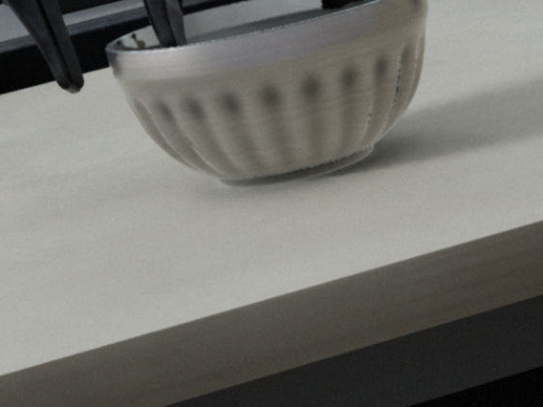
Which of point (48, 132) and the steel bowl at (287, 59) is the camera farther from?
A: point (48, 132)
B: the steel bowl at (287, 59)
-> A
From the camera's point of view, how much farther is point (302, 46) than point (424, 326)?
A: 11.5 centimetres
B: 18.9 centimetres
C: 31.1 centimetres
-> A
Find the depth of point (36, 51).
A: 140.8 centimetres
B: 291.3 centimetres
C: 68.0 centimetres
D: 602.9 centimetres
-> A
Does point (153, 171) lie beyond 60 centimetres of the camera?
A: Yes
B: No
-> A
Estimate the true distance between the steel bowl at (287, 59) and point (302, 46). (Unit: centimeters)
-> 0.8 centimetres.
Has point (215, 85) got more than 44 centimetres of space between it and the camera?
A: No
B: Yes
-> B
Range to point (234, 276)?
A: 115.8 centimetres
B: 69.0 centimetres
C: 41.1 centimetres
-> B
